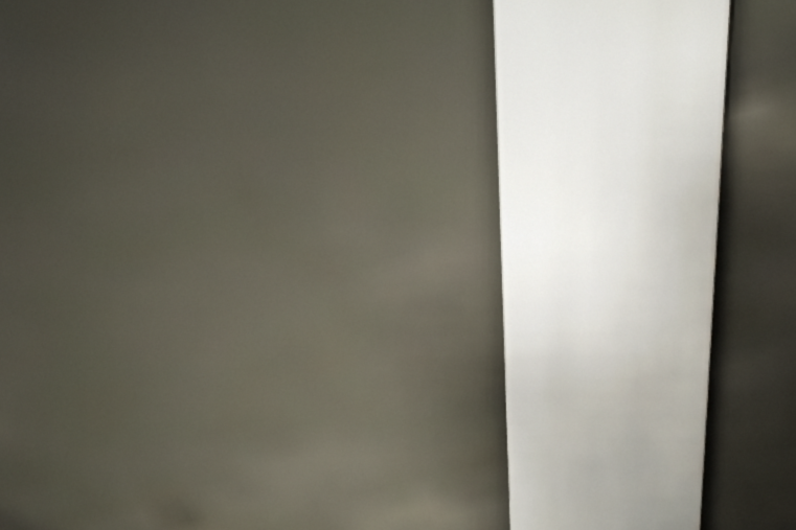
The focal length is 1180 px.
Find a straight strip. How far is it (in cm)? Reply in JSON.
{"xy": [566, 97], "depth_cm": 7.3}
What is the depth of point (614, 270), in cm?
7.8
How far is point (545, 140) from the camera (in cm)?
7.4
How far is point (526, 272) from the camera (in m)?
0.078
